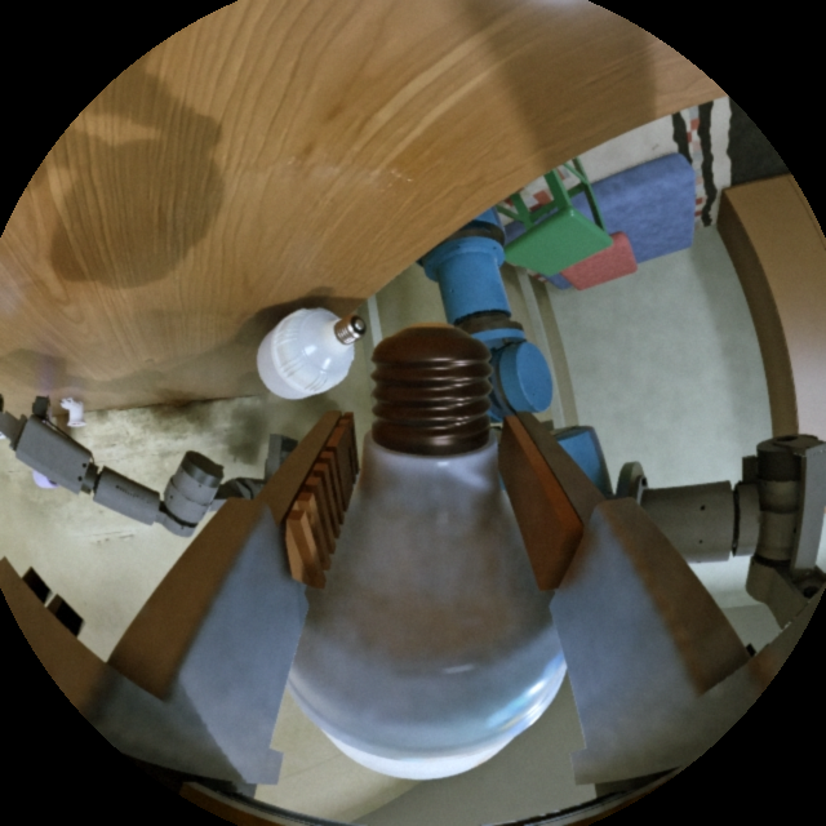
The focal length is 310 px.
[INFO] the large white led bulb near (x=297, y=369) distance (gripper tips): 253mm
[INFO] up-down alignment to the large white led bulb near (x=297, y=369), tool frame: down by 41mm
